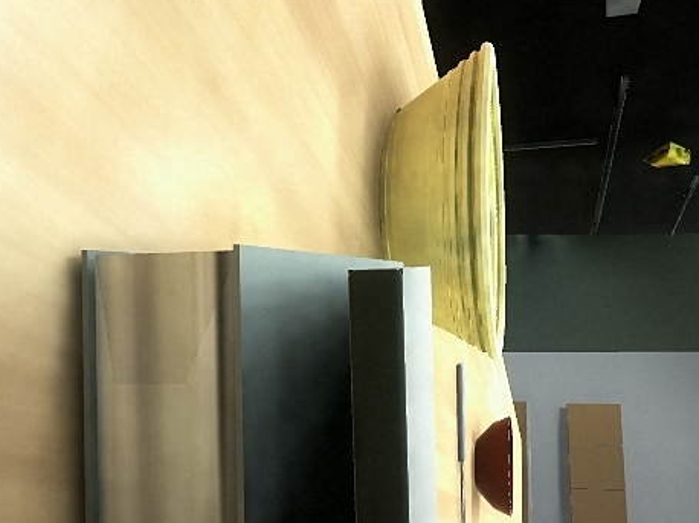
what depth is point (180, 224) at
Answer:
It's 16.4 cm away.
Next: point (478, 398) or the slender grey utensil at pixel (458, 400), which is closer to the camera?
Answer:
It looks like the slender grey utensil at pixel (458, 400) is nearer.
What is the distance between the camera and point (272, 200)?
Answer:
About 21.8 cm from the camera.
Can you estimate how far the thin dark book at pixel (391, 449) is from the yellow woven basket at pixel (458, 218)?
Answer:
That's roughly 22.3 cm.
What distance separates the dark red bowl at pixel (489, 481) from the camera?
Answer:
Depth: 76.3 cm.
Checking: how far is the thin dark book at pixel (391, 449) from my camera right now?
Answer:
About 10.5 cm.
